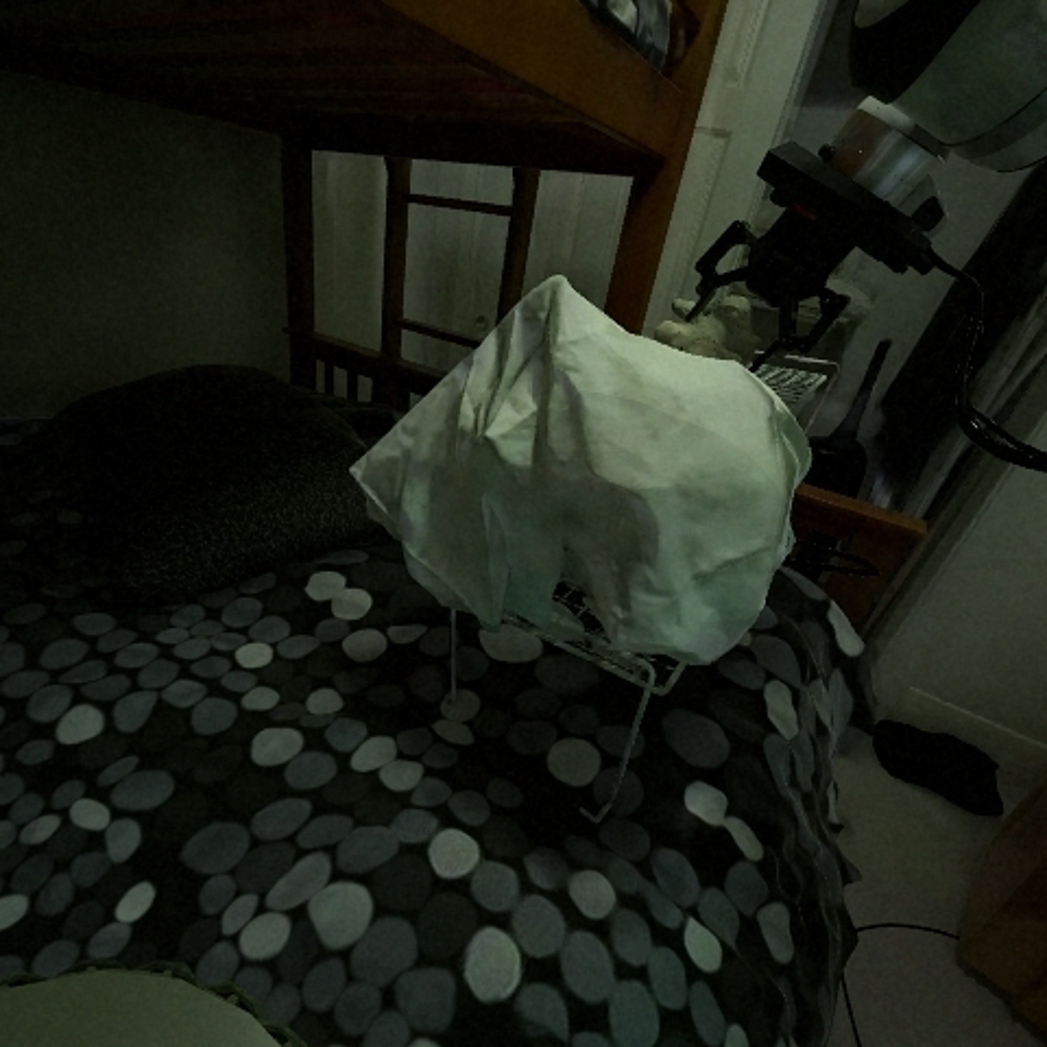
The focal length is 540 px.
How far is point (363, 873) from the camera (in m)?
0.448
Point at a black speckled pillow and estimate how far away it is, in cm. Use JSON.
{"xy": [241, 491], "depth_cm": 78.5}
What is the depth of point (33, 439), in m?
1.068
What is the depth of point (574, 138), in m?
1.010
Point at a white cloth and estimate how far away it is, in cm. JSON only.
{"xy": [662, 502], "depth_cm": 35.0}
